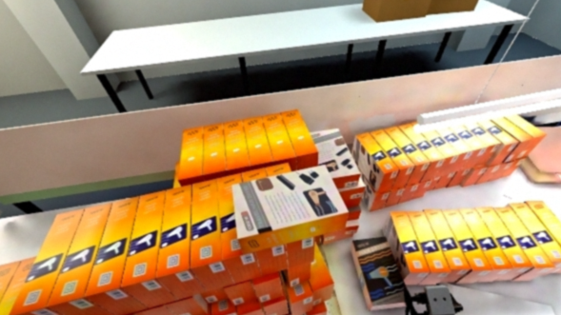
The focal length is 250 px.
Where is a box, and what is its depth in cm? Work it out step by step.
Location: (470, 176)
Edge pixels: (463, 187), (482, 164)
Size in the image = √((482 - 463)² + (187 - 164)²) = 30 px
Physical size ≈ 11.7 cm
Distance = focal length · physical size / size in the image = 250 · 11.7 / 30 = 97.5 cm
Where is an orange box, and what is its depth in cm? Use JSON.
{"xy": [554, 256], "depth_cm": 70.8}
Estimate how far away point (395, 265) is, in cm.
76.8
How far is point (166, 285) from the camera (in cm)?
44.1
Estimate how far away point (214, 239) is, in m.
0.46
